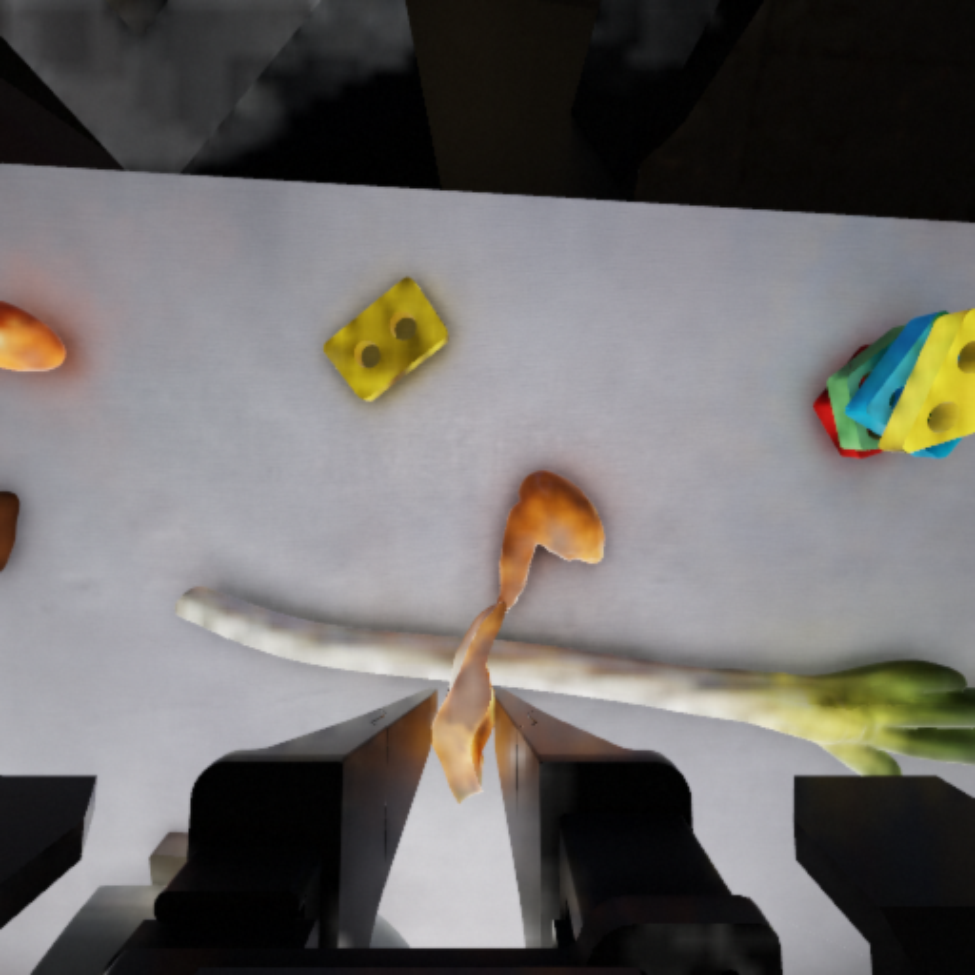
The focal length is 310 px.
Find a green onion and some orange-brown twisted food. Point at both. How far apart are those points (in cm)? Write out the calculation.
Green onion: at (937, 699), depth ≈ 16.3 cm
Orange-brown twisted food: at (465, 720), depth ≈ 11.7 cm
Gap across the image ≈ 24.6 cm
Depth gap = 16.3 − 11.7 = 4.6 cm
Total distance = √(gap across the image² + depth gap²) = √(24.6² + 4.6²) = 25.0 cm
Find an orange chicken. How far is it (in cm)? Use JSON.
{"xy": [545, 501], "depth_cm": 13.8}
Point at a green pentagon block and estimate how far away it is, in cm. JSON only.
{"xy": [869, 358], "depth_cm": 13.0}
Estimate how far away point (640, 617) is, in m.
0.17
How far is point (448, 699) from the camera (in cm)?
11.4
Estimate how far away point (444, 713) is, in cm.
11.4
